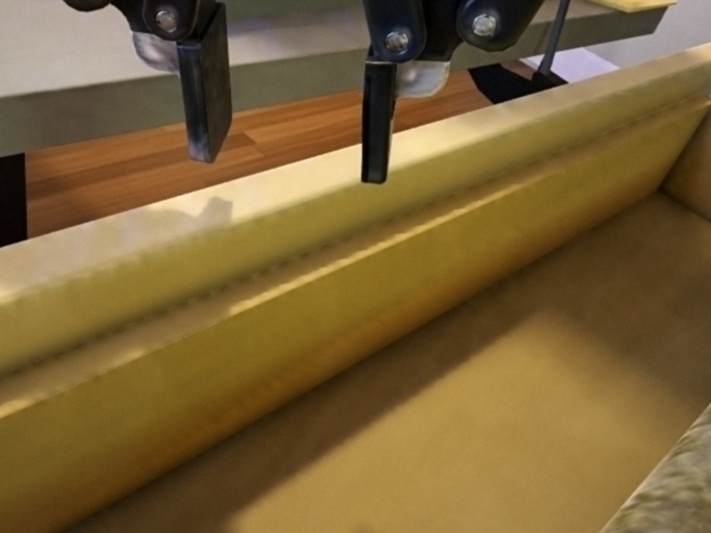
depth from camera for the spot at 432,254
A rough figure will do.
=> About 13 inches
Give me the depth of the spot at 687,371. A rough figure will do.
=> About 16 inches
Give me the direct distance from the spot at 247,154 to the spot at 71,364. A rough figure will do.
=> About 71 inches
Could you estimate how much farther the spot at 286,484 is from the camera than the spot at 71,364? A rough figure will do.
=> About 3 inches
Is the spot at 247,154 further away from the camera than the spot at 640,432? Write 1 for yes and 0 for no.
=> 1
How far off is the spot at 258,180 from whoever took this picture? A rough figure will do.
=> About 10 inches
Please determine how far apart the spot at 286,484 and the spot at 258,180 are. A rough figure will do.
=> About 4 inches
